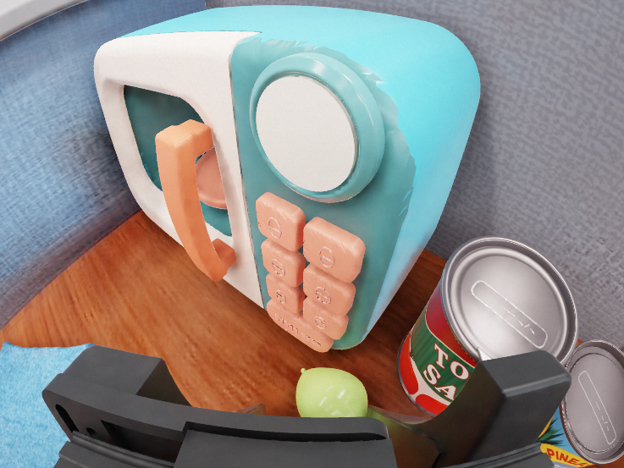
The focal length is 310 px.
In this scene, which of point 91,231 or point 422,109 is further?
point 91,231

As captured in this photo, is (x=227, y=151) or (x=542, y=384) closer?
(x=542, y=384)

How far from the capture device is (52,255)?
197 mm

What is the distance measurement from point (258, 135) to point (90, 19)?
195 millimetres

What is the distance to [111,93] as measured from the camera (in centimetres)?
16.2

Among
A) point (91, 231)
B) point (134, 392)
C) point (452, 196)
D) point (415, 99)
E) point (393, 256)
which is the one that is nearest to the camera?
point (134, 392)

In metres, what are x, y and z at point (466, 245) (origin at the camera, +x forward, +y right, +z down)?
(0.120, 0.066, 0.005)

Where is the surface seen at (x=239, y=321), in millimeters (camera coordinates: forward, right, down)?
(185, -46, 55)

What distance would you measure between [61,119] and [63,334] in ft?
0.523

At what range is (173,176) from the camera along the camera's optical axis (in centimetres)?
10.7

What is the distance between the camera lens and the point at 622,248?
0.109m

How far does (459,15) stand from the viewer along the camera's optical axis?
0.357 ft

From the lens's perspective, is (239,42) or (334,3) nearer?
(239,42)

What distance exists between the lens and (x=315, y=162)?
76 mm

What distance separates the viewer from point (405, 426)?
0.081m

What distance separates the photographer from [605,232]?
11.4 cm

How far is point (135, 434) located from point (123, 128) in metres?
0.212

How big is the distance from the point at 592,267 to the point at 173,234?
281 millimetres

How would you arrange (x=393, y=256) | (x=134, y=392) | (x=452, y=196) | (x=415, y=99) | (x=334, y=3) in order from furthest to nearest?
(x=452, y=196)
(x=334, y=3)
(x=393, y=256)
(x=415, y=99)
(x=134, y=392)

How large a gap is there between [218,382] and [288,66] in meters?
0.164

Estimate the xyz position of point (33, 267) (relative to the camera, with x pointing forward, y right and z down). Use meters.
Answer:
(0.183, -0.236, 0.029)

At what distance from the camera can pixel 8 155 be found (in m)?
0.135

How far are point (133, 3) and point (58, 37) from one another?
0.062 metres
